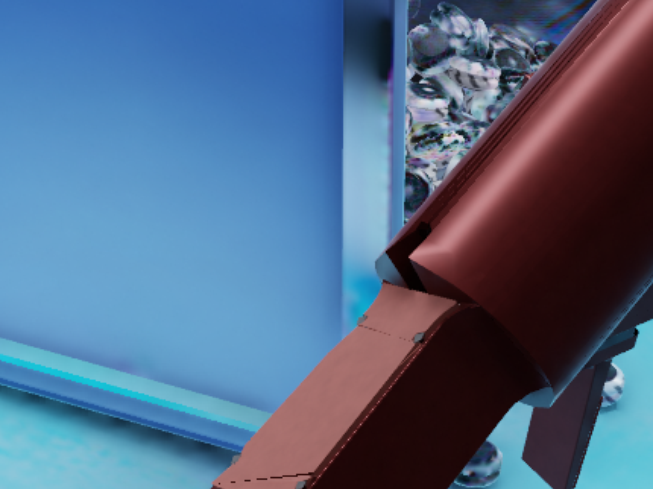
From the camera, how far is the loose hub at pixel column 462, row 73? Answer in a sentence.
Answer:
I'd estimate 130 cm.
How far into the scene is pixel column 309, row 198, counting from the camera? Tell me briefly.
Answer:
105 cm, roughly.
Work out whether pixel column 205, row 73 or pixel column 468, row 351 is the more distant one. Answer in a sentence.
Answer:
I'd go with pixel column 205, row 73.
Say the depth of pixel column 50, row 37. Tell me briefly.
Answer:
106 cm or so.
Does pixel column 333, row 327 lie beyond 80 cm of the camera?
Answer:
yes
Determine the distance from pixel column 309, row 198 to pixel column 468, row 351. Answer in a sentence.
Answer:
I get 29 cm.
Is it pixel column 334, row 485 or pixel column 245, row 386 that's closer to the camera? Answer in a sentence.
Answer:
It's pixel column 334, row 485.
